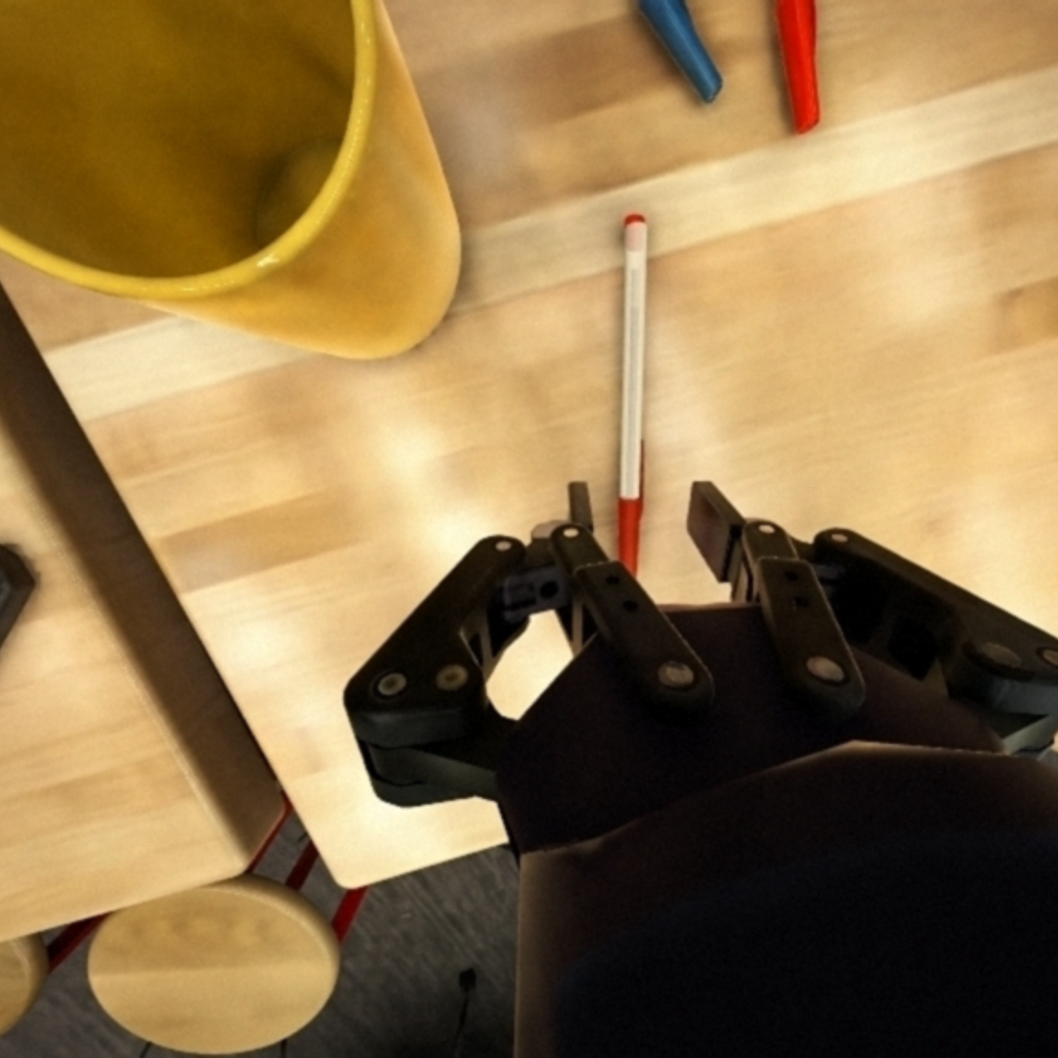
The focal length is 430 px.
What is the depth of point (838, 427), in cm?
19.8
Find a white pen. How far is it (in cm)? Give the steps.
Location: (636, 243)
Edge pixels: (630, 499), (636, 215)
Apparent size = sqrt((636 - 630)^2 + (499 - 215)^2) = 284 px
Actual size ≈ 10.8 cm
Depth = focal length * actual size / apparent size = 430 * 10.8 / 284 = 16.4 cm
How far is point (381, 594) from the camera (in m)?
0.198
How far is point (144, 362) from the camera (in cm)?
17.0
